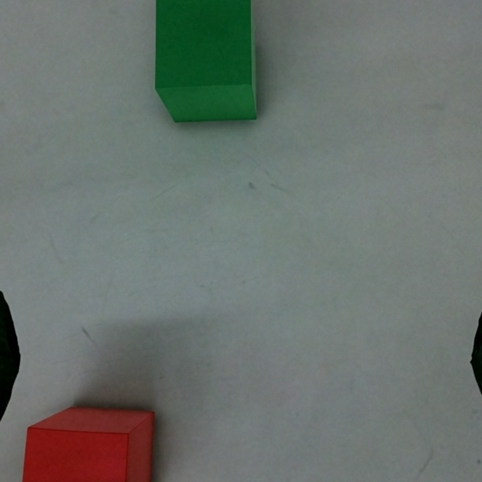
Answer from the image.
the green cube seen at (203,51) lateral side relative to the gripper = left
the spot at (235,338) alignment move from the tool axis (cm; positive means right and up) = [-0.4, -12.5]
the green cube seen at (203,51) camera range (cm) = 25.8
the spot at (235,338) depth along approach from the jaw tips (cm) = 14.9
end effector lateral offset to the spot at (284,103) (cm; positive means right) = 2.6
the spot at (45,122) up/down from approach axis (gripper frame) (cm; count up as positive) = -2.2
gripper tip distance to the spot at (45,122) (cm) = 26.4
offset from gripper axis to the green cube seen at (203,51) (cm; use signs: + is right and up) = [-2.0, 2.5]
